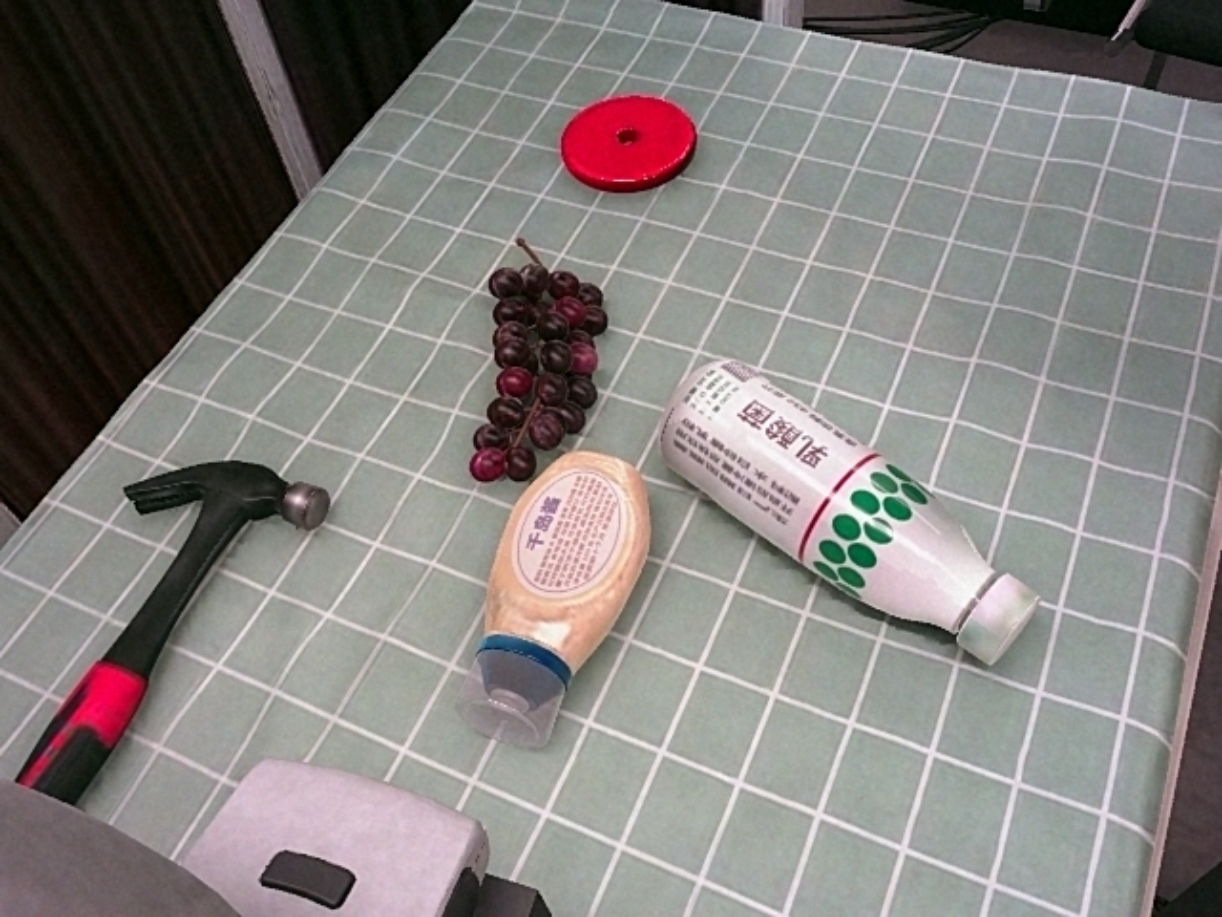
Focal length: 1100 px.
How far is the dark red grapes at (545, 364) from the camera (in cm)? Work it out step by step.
True size ≈ 5.8 cm
Endpoints: (494, 359), (595, 370)
Apparent size = √((595 − 494)² + (370 − 359)²) = 102 px
Depth = focal length × true size / apparent size = 1100 × 5.8 / 102 = 62.5 cm
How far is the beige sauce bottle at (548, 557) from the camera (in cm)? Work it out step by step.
True size ≈ 7.1 cm
Endpoints: (500, 539), (631, 589)
Apparent size = √((631 − 500)² + (589 − 539)²) = 140 px
Depth = focal length × true size / apparent size = 1100 × 7.1 / 140 = 55.8 cm
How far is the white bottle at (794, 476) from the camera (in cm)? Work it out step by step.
True size ≈ 18.0 cm
Endpoints: (674, 392), (977, 604)
Apparent size = √((977 − 674)² + (604 − 392)²) = 370 px
Depth = focal length × true size / apparent size = 1100 × 18.0 / 370 = 53.5 cm
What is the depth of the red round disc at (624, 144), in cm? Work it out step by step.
True size ≈ 9.5 cm
Endpoints: (561, 144), (696, 144)
Apparent size = 696 − 561 = 135 px
Depth = focal length × true size / apparent size = 1100 × 9.5 / 135 = 77.4 cm
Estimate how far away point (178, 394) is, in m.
0.69
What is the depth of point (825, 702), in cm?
53.5
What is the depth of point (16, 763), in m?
0.55
